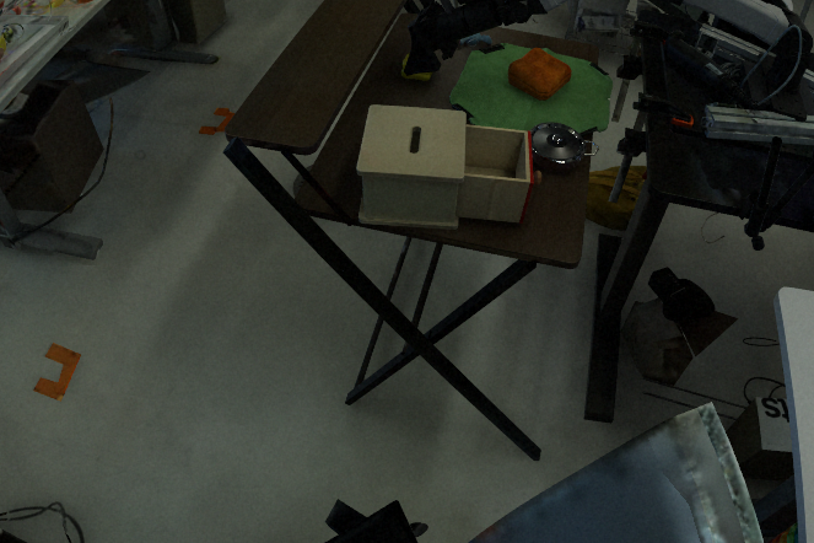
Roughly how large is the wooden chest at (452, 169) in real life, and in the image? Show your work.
Physical size ≈ 27.8 cm
Edges: (357, 163), (541, 175)
Size in pixels = sqrt((541 - 357)^2 + (175 - 163)^2) = 184 px
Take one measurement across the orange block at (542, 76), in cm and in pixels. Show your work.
Physical size ≈ 10.1 cm
Edges: (514, 60), (560, 87)
Size in pixels = sqrt((560 - 514)^2 + (87 - 60)^2) = 53 px
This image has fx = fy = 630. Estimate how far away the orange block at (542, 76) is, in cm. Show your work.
Depth = focal length * physical size / size in pixels = 630 * 10.1 / 53 = 120.1 cm
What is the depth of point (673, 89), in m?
1.098
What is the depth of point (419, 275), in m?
1.750
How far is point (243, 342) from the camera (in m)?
1.552
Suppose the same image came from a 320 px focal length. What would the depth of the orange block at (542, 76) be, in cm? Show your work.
Depth = focal length * physical size / size in pixels = 320 * 10.1 / 53 = 61.0 cm
